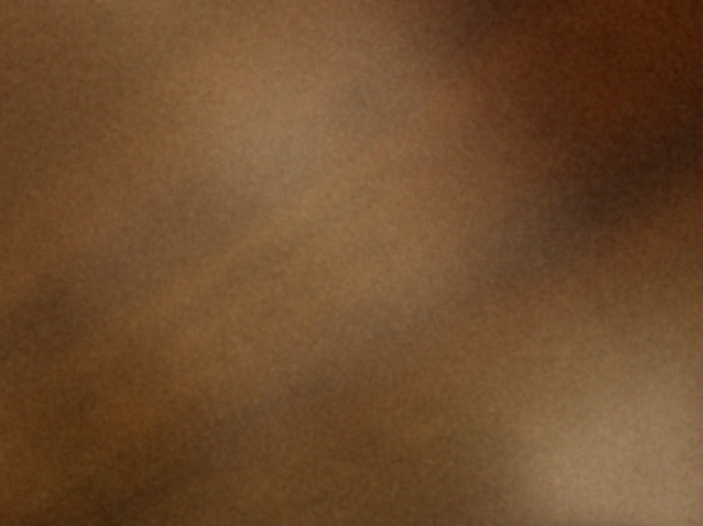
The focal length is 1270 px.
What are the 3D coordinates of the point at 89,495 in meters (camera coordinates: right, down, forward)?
(-0.026, 0.023, 0.127)

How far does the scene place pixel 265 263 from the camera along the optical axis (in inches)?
4.39

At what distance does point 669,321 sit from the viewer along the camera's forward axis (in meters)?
0.11

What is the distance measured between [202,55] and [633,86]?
0.114 feet

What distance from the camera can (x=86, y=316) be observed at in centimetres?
11.6

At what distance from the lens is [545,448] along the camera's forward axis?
0.12 metres

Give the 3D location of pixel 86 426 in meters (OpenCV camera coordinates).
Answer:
(-0.025, 0.016, 0.122)

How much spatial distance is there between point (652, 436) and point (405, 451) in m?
0.02

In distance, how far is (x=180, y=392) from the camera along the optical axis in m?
0.12

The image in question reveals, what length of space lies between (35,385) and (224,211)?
0.087ft

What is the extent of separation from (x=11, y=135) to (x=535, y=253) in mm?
45

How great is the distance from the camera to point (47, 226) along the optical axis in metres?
0.11

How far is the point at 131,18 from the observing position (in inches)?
3.96

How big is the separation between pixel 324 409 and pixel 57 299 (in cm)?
2.6

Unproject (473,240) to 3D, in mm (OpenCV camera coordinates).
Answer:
(11, -2, 109)

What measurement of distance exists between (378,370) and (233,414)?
0.048 ft

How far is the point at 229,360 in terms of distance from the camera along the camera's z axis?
4.62 inches

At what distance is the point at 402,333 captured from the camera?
4.52 inches
